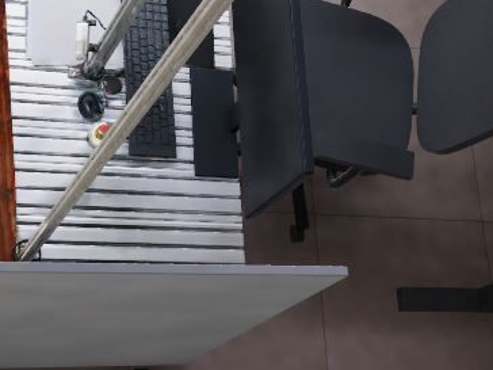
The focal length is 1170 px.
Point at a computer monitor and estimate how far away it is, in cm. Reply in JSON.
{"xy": [260, 72], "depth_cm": 251.9}
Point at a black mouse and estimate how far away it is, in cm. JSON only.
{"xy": [91, 105], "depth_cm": 259.2}
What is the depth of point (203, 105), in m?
2.729
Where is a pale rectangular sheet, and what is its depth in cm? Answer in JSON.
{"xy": [26, 42], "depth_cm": 263.1}
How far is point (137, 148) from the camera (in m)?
2.614
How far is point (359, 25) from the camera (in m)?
3.315
